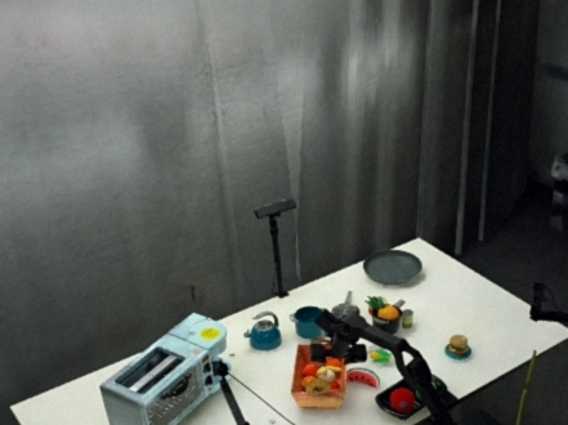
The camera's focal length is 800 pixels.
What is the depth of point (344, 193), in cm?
399.8
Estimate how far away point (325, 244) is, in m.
4.06
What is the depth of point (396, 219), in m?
4.33
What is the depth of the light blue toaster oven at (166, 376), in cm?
266.7
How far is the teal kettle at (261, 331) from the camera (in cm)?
300.0
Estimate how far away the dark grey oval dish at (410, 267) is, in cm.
340.3
